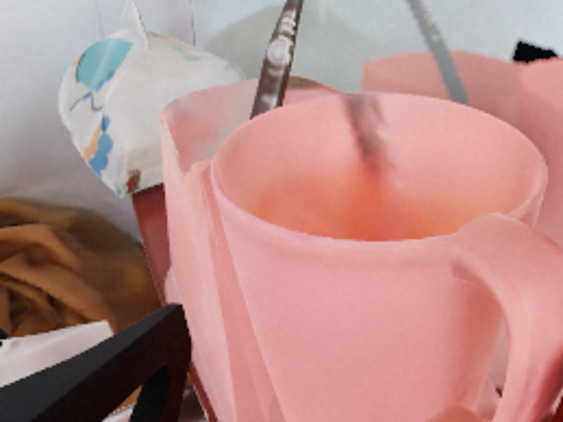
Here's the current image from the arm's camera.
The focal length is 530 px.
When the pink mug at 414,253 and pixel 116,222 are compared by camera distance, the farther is pixel 116,222.
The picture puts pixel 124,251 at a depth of 602 millimeters.
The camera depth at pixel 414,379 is 117 millimeters.
